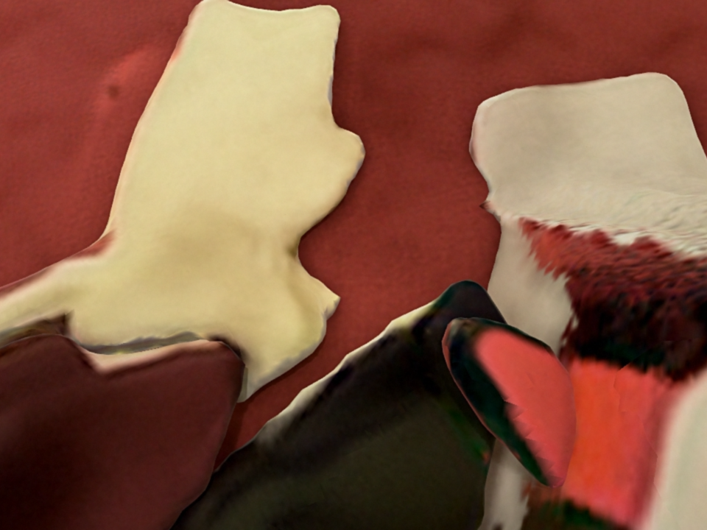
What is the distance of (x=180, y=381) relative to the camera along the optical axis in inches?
13.10

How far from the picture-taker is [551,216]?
0.380 m

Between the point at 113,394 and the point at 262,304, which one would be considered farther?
the point at 262,304

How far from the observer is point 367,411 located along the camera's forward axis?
319mm

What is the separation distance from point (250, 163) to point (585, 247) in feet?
0.680

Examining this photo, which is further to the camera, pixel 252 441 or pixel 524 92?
pixel 524 92

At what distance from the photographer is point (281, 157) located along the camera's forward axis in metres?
0.439

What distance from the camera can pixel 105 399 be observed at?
32.3cm

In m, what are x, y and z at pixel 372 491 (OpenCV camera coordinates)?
(0.008, 0.097, 0.304)

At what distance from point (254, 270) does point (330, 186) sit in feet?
0.258

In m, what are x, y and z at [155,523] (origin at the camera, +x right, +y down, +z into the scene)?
(-0.084, 0.109, 0.297)

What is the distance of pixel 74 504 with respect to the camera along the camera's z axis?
11.59 inches

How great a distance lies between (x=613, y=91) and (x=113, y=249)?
12.18 inches

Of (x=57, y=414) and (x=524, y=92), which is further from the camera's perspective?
(x=524, y=92)

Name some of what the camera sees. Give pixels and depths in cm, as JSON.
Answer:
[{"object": "patterned garment", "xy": [536, 425], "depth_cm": 27.2}]

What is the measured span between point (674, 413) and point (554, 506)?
5.7 cm

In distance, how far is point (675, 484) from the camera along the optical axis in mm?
232

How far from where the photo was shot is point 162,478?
30.0 centimetres
